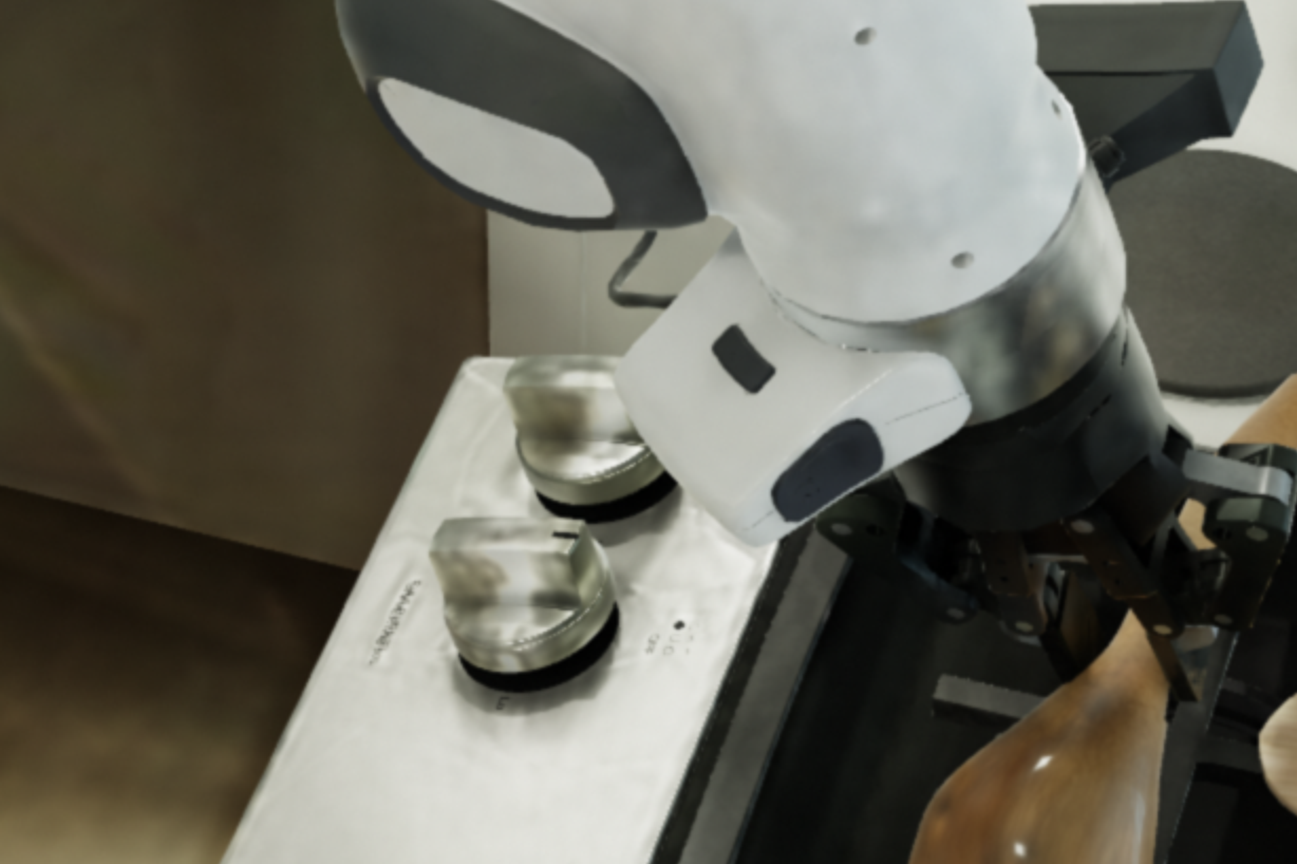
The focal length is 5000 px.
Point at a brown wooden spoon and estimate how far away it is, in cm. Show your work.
Location: (1055, 822)
Endpoints: (927, 807), (1157, 825)
Size in the image = sqrt((1157 - 927)^2 + (825 - 807)^2) = 231 px
Real size: about 6.4 cm
Distance = focal length * real size / size in the image = 5000 * 6.4 / 231 = 138.5 cm
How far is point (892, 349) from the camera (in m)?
1.235
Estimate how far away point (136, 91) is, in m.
2.382
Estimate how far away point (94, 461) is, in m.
2.579
